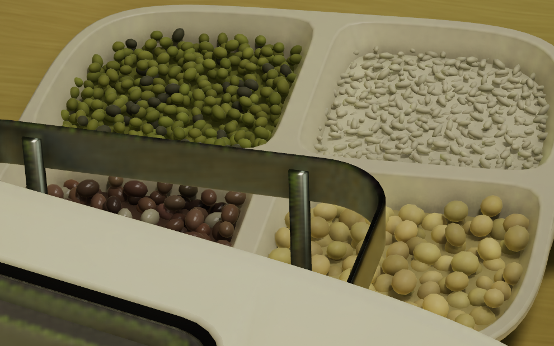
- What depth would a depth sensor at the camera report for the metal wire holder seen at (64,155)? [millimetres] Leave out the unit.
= 478
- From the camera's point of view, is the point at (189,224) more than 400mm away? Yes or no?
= Yes.
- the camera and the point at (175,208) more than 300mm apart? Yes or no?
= Yes.
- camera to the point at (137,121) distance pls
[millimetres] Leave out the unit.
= 643
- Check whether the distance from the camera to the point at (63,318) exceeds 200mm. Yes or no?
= Yes.
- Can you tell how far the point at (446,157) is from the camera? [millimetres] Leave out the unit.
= 623
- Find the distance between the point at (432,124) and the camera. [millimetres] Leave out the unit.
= 638
